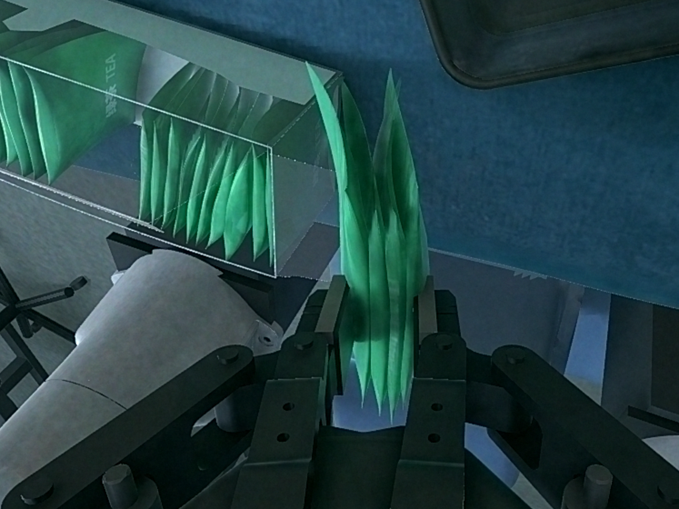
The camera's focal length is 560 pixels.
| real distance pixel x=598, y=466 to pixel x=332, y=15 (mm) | 293 |
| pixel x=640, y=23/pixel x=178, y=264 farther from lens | pixel x=178, y=264 |
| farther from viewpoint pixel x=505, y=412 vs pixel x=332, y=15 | pixel x=332, y=15 |
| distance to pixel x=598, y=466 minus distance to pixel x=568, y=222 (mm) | -247 |
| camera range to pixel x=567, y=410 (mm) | 119 |
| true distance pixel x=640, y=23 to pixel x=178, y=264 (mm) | 428 |
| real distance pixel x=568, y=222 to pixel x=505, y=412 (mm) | 247 |
